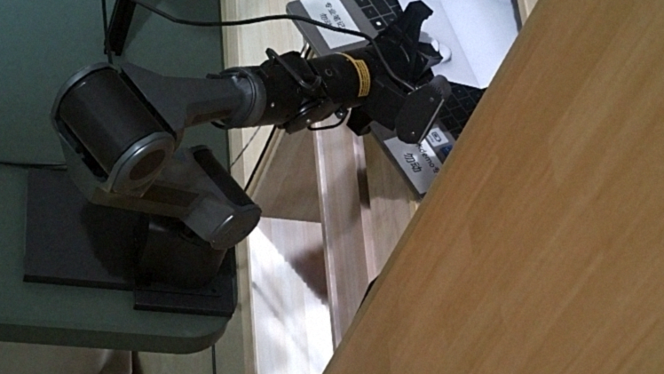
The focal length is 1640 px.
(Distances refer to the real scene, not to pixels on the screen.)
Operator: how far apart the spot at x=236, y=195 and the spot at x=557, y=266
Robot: 0.46 meters
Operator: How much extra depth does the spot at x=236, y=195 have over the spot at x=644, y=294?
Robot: 0.52 meters
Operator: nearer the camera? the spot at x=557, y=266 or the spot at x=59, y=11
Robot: the spot at x=557, y=266
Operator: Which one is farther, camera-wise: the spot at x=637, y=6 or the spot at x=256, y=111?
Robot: the spot at x=256, y=111
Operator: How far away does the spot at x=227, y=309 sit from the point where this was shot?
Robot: 1.73 meters
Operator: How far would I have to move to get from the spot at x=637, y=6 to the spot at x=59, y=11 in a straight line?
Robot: 0.93 meters
